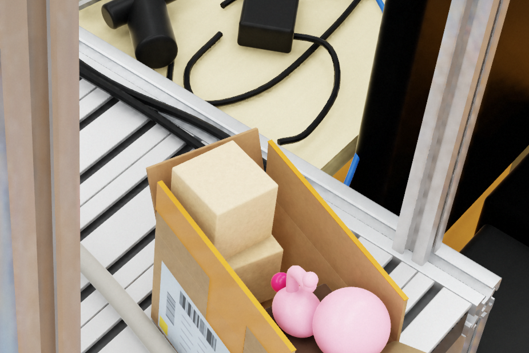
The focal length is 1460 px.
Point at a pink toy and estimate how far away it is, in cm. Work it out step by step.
Location: (354, 335)
Endpoints: (273, 298), (388, 338)
Size in the image = √((388 - 273)² + (338 - 298)²) = 122 px
Actual size ≈ 8.2 cm
Distance = focal length × actual size / size in the image = 1460 × 8.2 / 122 = 98.1 cm
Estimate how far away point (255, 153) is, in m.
1.028
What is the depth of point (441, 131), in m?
1.063
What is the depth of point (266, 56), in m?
1.324
